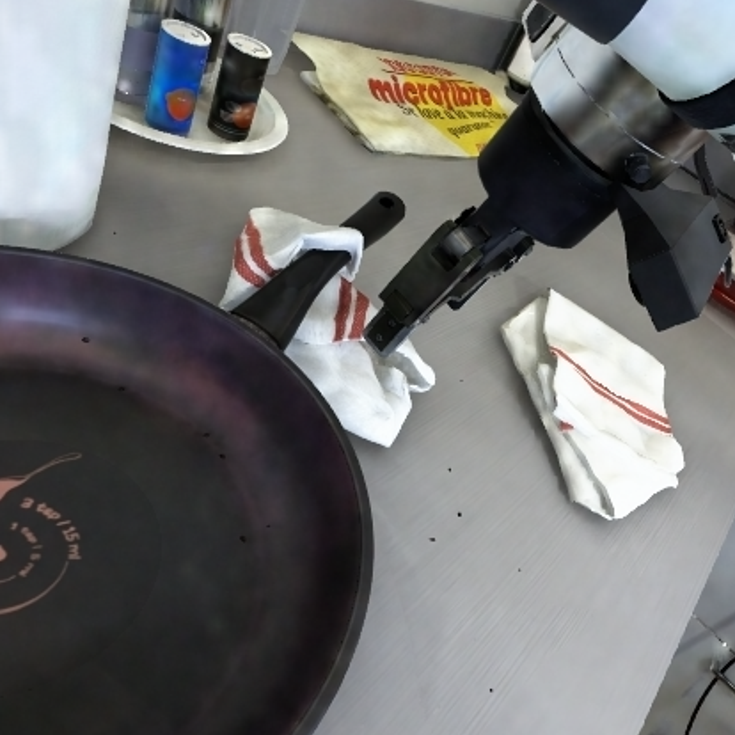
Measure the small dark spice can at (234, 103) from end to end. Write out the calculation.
Real span ≈ 9.8 cm
Edge pixels: (225, 140), (251, 37)
Span in pixels = √((251 - 225)² + (140 - 37)²) = 106 px
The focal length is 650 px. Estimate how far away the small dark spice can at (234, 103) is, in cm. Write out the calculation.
Depth = focal length × real span / span in pixels = 650 × 9.8 / 106 = 60.1 cm
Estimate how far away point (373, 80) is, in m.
0.889
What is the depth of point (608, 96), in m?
0.285
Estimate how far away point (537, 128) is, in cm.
31.0
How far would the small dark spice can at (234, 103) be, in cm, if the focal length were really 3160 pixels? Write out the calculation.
Depth = focal length × real span / span in pixels = 3160 × 9.8 / 106 = 292.2 cm
